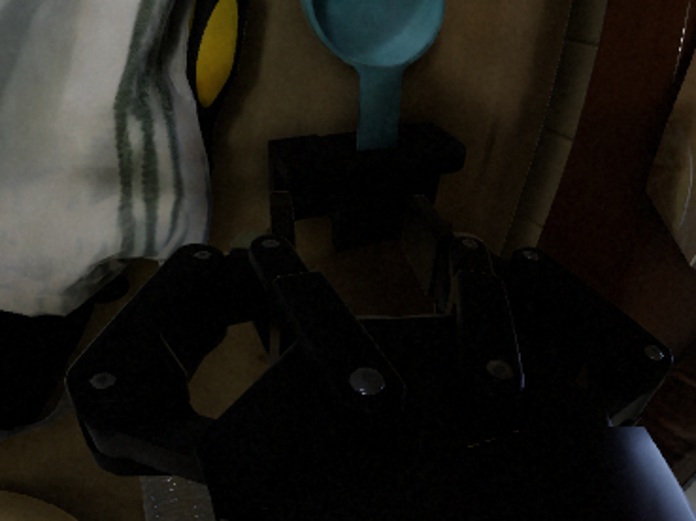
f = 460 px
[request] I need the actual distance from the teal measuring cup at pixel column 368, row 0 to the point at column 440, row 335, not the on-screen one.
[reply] 0.19 metres
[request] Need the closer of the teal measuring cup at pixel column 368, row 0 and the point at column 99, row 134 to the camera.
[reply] The point at column 99, row 134
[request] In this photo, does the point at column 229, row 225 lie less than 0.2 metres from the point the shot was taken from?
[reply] Nope
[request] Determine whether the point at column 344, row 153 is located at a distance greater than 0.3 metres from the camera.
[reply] Nope
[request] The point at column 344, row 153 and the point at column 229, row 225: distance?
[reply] 0.08 metres
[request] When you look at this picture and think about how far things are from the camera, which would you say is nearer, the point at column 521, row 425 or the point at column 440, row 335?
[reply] The point at column 521, row 425
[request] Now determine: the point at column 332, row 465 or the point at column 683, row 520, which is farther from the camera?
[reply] The point at column 332, row 465
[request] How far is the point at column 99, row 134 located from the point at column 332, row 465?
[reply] 0.16 metres
